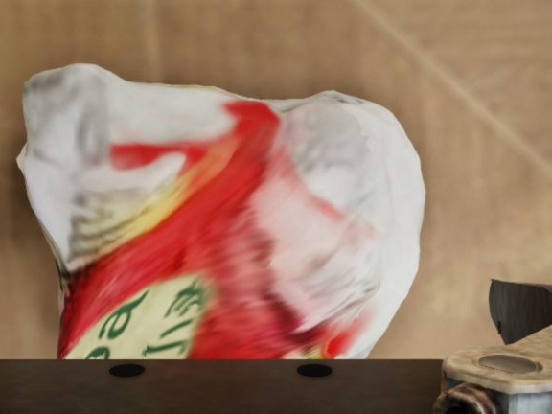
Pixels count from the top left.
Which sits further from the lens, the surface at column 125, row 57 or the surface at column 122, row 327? surface at column 125, row 57
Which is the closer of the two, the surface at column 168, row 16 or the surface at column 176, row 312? surface at column 176, row 312
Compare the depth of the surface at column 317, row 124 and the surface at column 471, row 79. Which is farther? surface at column 471, row 79
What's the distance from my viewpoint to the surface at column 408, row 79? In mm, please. 199
